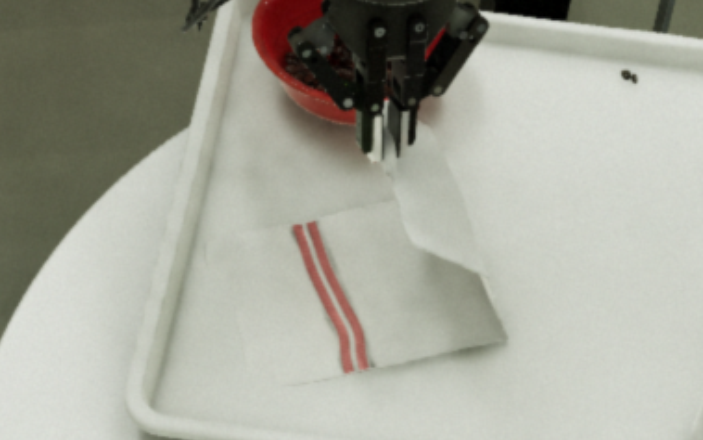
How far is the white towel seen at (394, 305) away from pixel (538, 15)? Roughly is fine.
Roughly 2 ft

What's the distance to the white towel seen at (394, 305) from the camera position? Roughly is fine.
Roughly 4 ft

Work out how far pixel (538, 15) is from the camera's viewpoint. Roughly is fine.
Roughly 6 ft

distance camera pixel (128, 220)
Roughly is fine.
Roughly 4 ft

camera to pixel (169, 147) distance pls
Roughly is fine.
Roughly 4 ft

